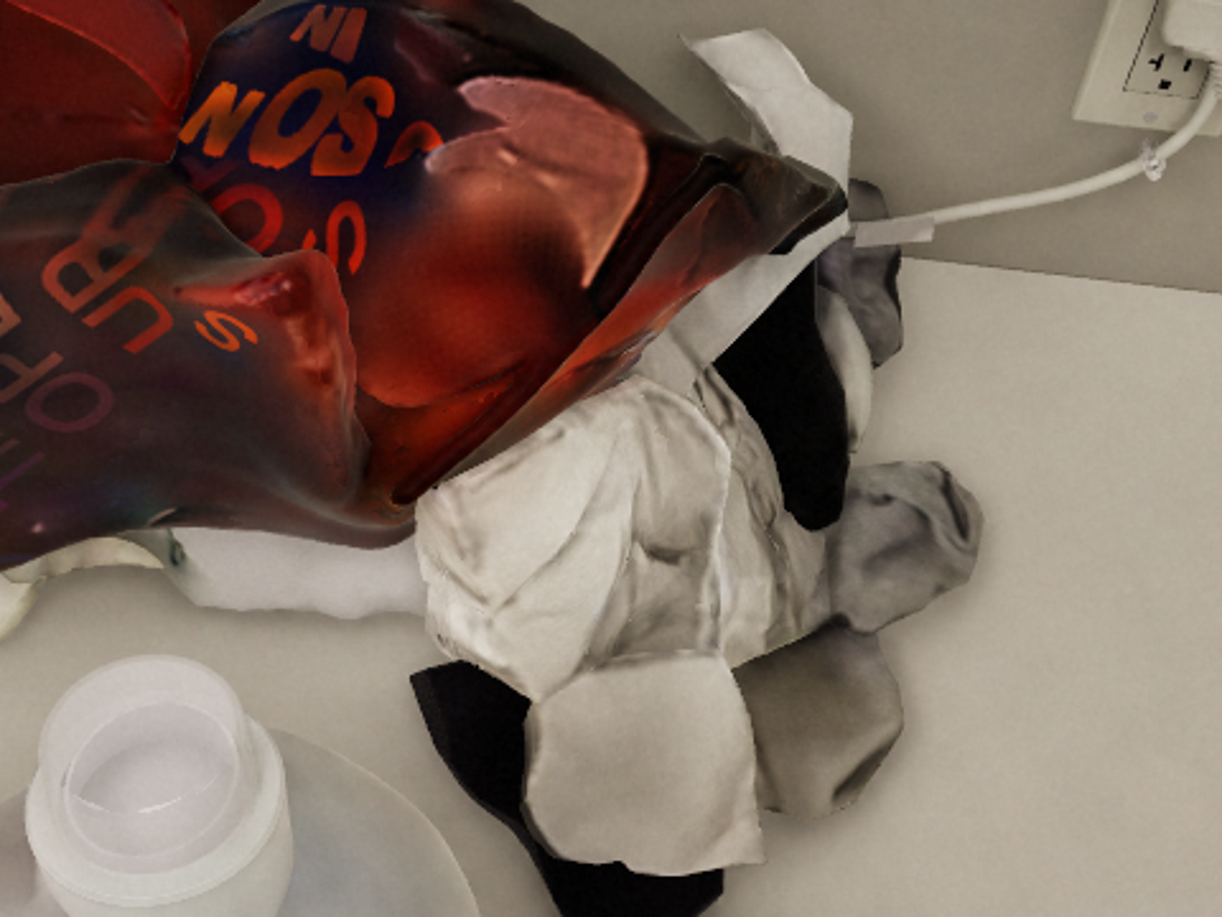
The camera depth at the grey sock seen at (912, 526) is 32.6in.
The camera depth at the off-white cloth seen at (632, 798) is 27.7in.
The camera depth at the white crumpled cloth seen at (548, 515) is 26.0in.
The span of the white crumpled cloth seen at (548, 515) from edge to edge is 4.5in.
The estimated width of the off-white cloth seen at (632, 798) is 3.4in.
